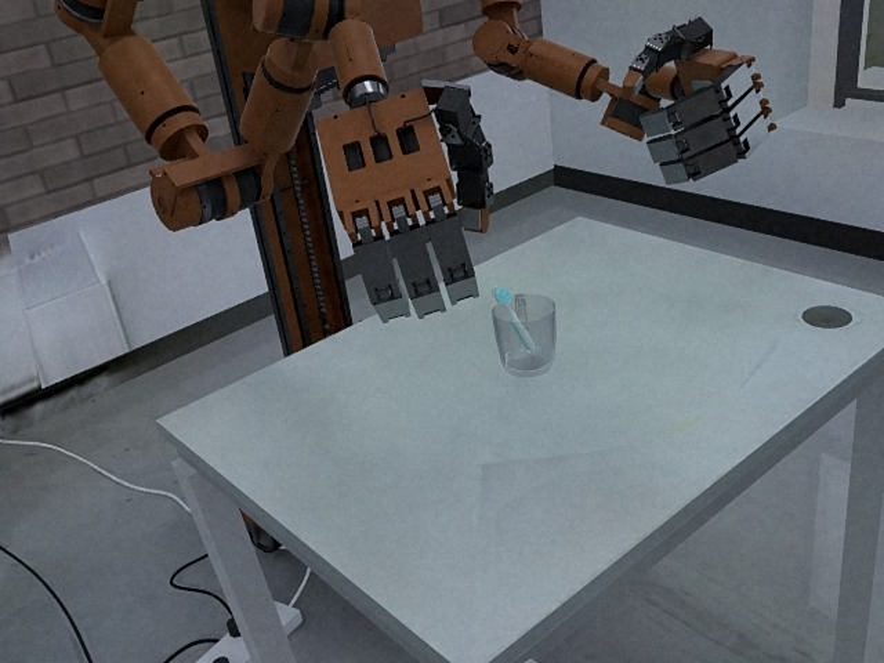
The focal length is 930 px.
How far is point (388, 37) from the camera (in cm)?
157.8
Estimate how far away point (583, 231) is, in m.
1.569
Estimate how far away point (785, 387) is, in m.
1.087
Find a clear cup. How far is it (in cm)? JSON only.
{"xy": [521, 346], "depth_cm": 114.4}
